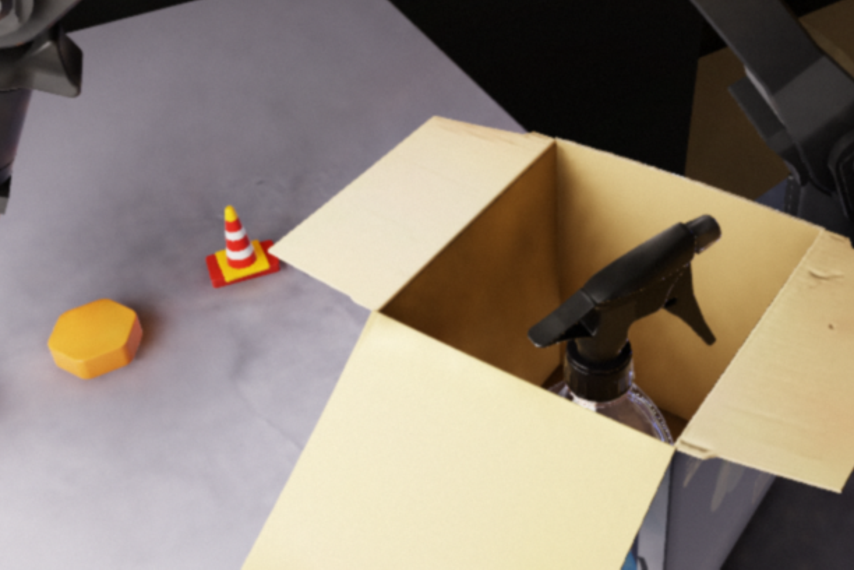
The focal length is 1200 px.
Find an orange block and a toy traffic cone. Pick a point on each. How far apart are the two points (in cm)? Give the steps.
Orange block: pixel (87, 340), depth: about 69.8 cm
Toy traffic cone: pixel (251, 254), depth: about 74.9 cm
Gap across the image: about 9.7 cm
Depth gap = 74.9 - 69.8 = 5.1 cm
Total distance = sqrt(gap across the image^2 + depth gap^2) = sqrt(9.7^2 + 5.1^2) = 11.0 cm
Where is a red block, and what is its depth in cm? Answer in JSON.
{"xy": [211, 263], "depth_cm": 75.7}
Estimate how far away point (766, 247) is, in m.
0.553
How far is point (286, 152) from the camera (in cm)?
85.5
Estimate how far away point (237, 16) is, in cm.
100.5
